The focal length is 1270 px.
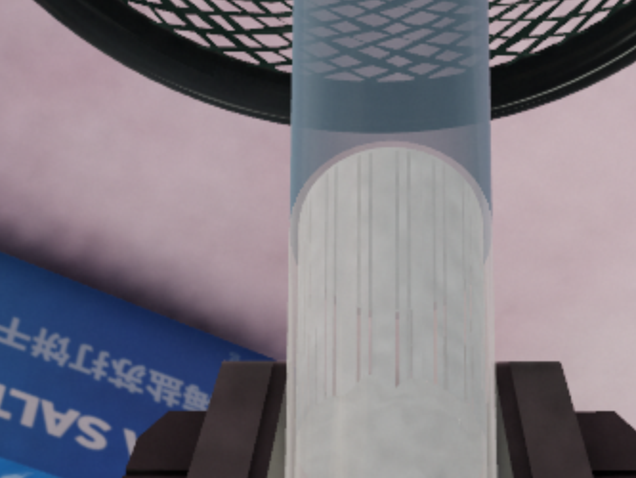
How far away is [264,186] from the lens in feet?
0.90

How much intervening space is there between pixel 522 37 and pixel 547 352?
0.575 feet

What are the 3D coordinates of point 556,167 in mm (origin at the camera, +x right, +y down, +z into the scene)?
(51, -15, 267)

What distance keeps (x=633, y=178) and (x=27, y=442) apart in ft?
0.45

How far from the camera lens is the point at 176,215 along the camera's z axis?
0.922 ft

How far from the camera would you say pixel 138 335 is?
0.29 metres

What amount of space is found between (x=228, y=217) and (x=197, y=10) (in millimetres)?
139

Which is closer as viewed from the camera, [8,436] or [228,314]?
[8,436]

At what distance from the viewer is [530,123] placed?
0.26 metres

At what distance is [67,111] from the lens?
0.26 meters

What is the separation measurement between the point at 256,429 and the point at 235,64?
0.05 metres

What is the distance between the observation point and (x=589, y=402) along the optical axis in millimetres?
318

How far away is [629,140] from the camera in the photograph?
26.1cm

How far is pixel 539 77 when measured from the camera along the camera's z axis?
0.14 meters

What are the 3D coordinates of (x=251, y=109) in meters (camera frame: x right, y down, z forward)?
(-0.007, -0.014, 0.141)

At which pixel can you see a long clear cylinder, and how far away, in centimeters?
(424, 314), 11.3 centimeters

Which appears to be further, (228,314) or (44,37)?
(228,314)
